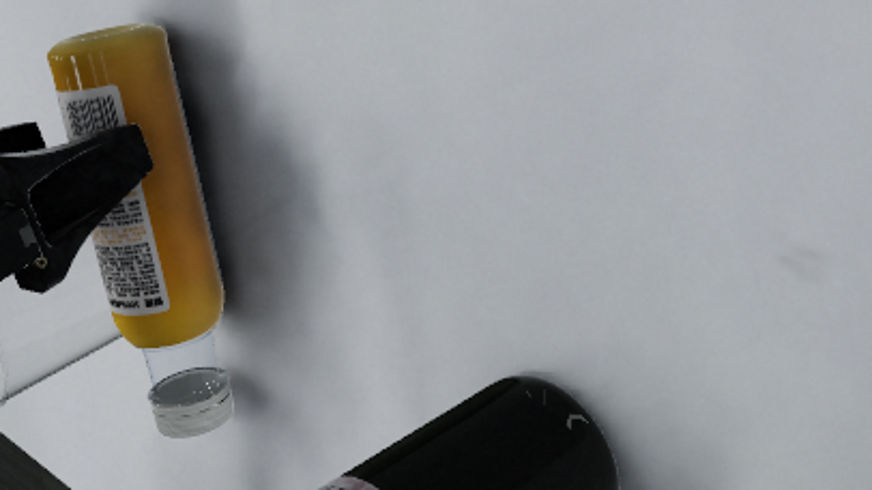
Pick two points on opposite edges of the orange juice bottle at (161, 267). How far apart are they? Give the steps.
Actual span ≈ 17.7 cm
Opposite edges: (102, 30), (195, 401)
Span in the image = √((195 - 102)² + (401 - 30)²) = 382 px
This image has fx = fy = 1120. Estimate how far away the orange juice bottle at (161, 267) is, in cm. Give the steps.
Depth = focal length × actual span / span in the image = 1120 × 17.7 / 382 = 51.9 cm
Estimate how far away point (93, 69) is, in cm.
47.7
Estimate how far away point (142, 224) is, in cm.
49.2
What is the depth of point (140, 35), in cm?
48.5
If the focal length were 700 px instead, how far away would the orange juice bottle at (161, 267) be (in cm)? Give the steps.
Depth = focal length × actual span / span in the image = 700 × 17.7 / 382 = 32.4 cm
